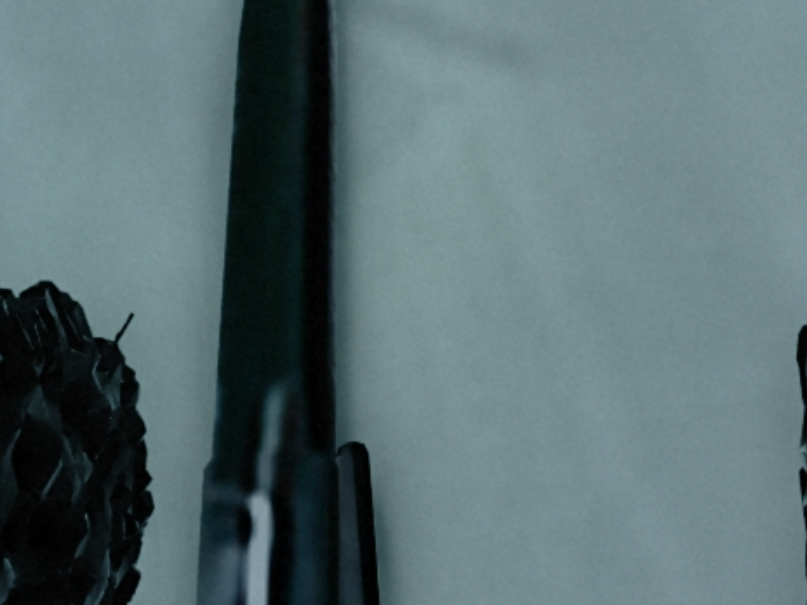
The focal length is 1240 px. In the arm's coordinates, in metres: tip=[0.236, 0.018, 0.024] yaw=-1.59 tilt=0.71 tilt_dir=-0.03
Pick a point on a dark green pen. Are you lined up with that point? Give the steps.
Dark green pen: at (300, 532)
Spot straight below the gripper: (459, 541)
Gap right in the image ~ -0.013 m
Gap up in the image ~ -0.001 m
Image right, in the arm's axes = (cos(yaw), sin(yaw)) = (cos(-1.59), sin(-1.59)) = (-0.019, -1.000)
Image up, in the arm's axes = (-sin(yaw), cos(yaw)) = (1.000, -0.019)
Move = gap right * image right + gap up * image up = -0.013 * (-0.019, -1.000) + (-0.001) * (1.000, -0.019) = (-0.001, 0.013) m
New position = tip + move = (0.236, 0.018) + (-0.001, 0.013) = (0.235, 0.031) m
Length of the move = sqrt((-0.001)**2 + 0.013**2) = 0.013 m
Lined up (within 0.02 m)? 0.013 < 0.02, so yes
